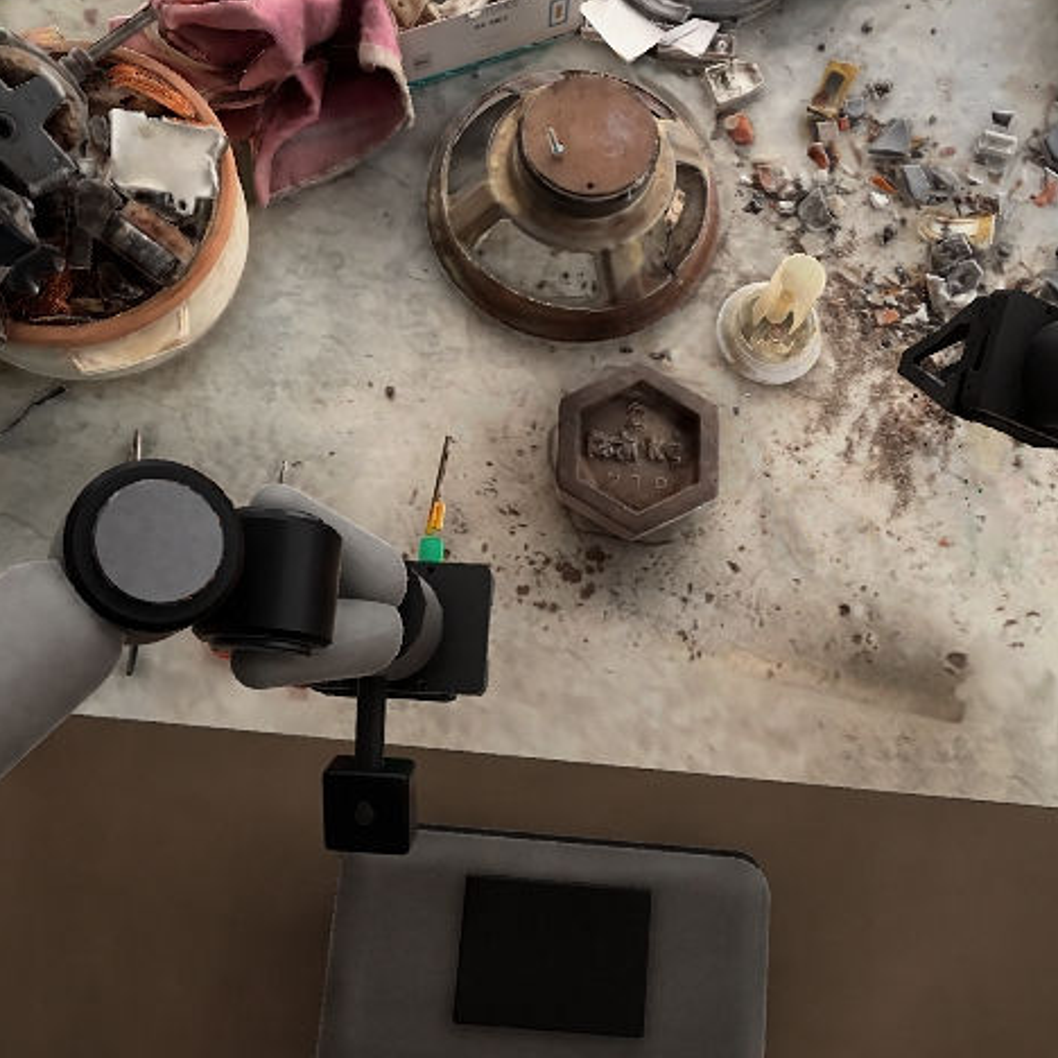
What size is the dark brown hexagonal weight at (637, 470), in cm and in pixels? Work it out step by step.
True size ≈ 11.5 cm
Opposite edges: (637, 361), (637, 537)
Size in the image = 537 − 361 = 176 px
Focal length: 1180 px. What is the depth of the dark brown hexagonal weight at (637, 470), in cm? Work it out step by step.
Distance = focal length × true size / size in the image = 1180 × 11.5 / 176 = 77.1 cm
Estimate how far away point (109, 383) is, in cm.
76.7
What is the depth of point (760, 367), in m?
0.788
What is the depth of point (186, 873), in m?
1.415
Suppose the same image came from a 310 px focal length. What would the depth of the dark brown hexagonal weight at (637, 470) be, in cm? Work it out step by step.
Distance = focal length × true size / size in the image = 310 × 11.5 / 176 = 20.3 cm
